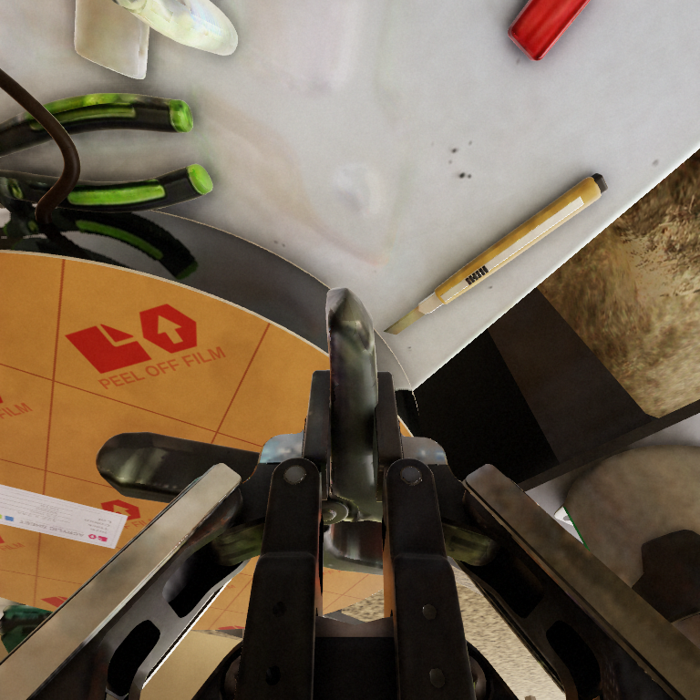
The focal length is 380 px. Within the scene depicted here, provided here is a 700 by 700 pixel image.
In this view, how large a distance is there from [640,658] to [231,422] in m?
0.216

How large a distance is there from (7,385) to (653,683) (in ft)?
0.976

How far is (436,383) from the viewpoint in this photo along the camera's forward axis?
124.7cm

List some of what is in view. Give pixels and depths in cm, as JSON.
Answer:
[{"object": "red lighter", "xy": [541, 24], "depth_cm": 17.7}, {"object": "yellow utility knife", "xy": [478, 269], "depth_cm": 25.3}, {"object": "black power cord", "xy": [9, 86], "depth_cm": 16.5}]

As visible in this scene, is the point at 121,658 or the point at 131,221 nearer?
the point at 121,658

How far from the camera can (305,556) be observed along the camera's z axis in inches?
2.94

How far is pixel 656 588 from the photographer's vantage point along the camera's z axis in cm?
31.9

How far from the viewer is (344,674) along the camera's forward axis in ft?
0.212

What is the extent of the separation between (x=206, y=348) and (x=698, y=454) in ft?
1.518

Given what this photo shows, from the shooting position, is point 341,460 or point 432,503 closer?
point 432,503

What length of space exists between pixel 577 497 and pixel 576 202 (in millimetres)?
329

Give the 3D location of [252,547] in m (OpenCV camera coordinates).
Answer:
(-0.024, 0.049, 0.094)

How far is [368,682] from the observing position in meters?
0.064

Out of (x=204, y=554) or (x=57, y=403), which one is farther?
(x=57, y=403)

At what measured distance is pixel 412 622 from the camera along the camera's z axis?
0.065 m

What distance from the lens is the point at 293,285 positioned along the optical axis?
0.238 metres

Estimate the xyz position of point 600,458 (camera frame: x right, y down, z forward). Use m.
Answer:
(0.256, 0.111, 0.388)

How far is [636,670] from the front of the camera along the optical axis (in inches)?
2.49
